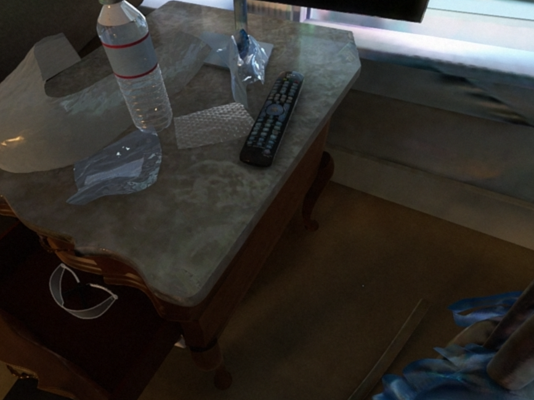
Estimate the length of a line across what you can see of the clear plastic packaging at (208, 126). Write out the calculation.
True size ≈ 12.1 cm
Edge pixels: (175, 134), (251, 116)
Size in pixels = √((251 - 175)² + (134 - 116)²) = 78 px
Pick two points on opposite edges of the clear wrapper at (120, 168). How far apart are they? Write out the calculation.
True size ≈ 13.2 cm
Edge pixels: (78, 190), (161, 148)
Size in pixels = √((161 - 78)² + (190 - 148)²) = 93 px
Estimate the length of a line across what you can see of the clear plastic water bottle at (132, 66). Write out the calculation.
True size ≈ 6.2 cm
Edge pixels: (114, 74), (156, 58)
Size in pixels = √((156 - 114)² + (74 - 58)²) = 45 px
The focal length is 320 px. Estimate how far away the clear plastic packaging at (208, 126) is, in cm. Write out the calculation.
Distance from the camera = focal length × true size / size in pixels = 320 × 12.1 / 78 = 49.6 cm
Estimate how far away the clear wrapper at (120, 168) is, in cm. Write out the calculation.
Distance from the camera = focal length × true size / size in pixels = 320 × 13.2 / 93 = 45.4 cm
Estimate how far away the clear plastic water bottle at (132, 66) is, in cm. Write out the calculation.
Distance from the camera = focal length × true size / size in pixels = 320 × 6.2 / 45 = 44.1 cm
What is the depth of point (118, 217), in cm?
42.2
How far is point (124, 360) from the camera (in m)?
0.54
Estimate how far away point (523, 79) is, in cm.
61.6
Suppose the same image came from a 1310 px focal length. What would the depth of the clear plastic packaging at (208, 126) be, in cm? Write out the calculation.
Distance from the camera = focal length × true size / size in pixels = 1310 × 12.1 / 78 = 203.2 cm
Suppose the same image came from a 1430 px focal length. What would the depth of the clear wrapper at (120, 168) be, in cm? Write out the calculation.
Distance from the camera = focal length × true size / size in pixels = 1430 × 13.2 / 93 = 203.0 cm
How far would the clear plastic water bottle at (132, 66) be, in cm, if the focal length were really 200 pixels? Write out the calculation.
Distance from the camera = focal length × true size / size in pixels = 200 × 6.2 / 45 = 27.6 cm
